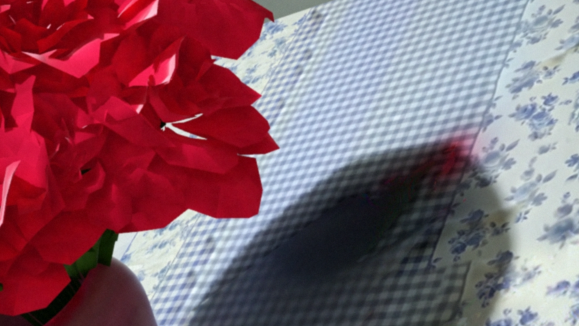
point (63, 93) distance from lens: 56.8 cm
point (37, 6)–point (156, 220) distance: 14.3 cm
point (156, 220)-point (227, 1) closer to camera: Point (156, 220)
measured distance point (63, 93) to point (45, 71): 2.4 cm
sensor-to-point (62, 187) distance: 54.8 cm
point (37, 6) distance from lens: 62.2 cm
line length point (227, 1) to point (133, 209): 19.2 cm
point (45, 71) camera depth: 58.4 cm
